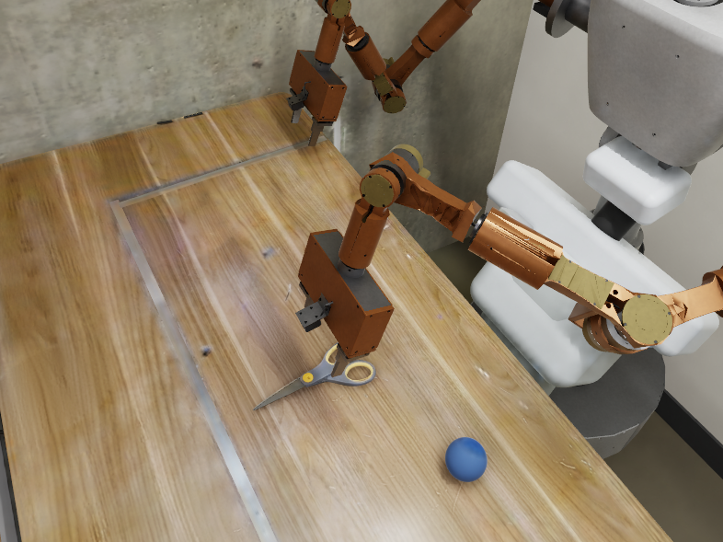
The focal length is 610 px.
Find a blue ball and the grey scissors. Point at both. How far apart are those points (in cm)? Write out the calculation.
Blue ball: pixel (463, 455), depth ≈ 82.4 cm
Grey scissors: pixel (310, 379), depth ≈ 94.4 cm
Difference across the image ≈ 22.8 cm
Depth difference = 94.4 − 82.4 = 12.0 cm
Straight-line distance = √(difference across the image² + depth difference²) = √(22.8² + 12.0²) = 25.8 cm
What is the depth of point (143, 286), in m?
1.075
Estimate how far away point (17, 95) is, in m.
1.240
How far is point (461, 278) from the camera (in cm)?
228.0
